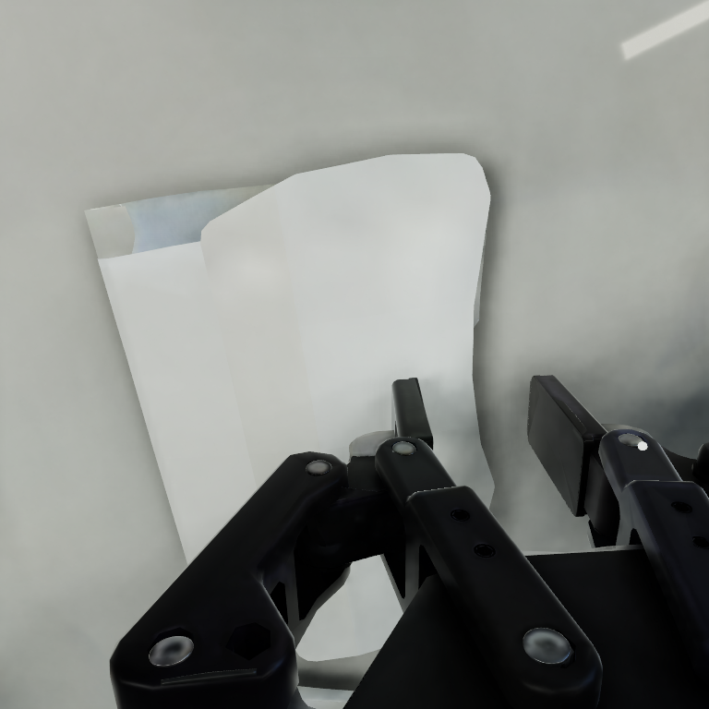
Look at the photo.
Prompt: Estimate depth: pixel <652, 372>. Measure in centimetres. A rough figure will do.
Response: It's 19 cm away.

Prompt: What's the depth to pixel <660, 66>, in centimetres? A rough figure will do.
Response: 16 cm or so.

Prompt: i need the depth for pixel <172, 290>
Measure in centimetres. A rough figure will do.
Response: It's 17 cm away.

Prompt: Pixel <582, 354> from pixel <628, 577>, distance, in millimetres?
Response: Somewhere around 107 mm.

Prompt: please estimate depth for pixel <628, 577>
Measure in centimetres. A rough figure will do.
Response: It's about 9 cm away.

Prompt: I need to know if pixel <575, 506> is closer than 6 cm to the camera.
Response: no

